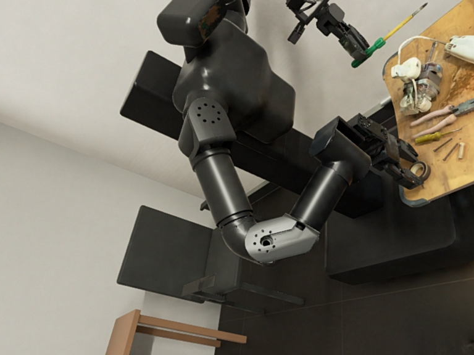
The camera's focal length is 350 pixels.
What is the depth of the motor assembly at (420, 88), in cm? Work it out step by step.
Physical span ~ 15.4 cm
Endpoints: (413, 57), (425, 111)
Span in the image = sqrt((425 - 413)**2 + (111 - 57)**2) = 55 px
Distance = focal length * physical span / span in the image = 350 * 15.4 / 55 = 98.0 cm
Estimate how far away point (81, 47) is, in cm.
172.4
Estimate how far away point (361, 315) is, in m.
1.540
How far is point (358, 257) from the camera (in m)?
1.328
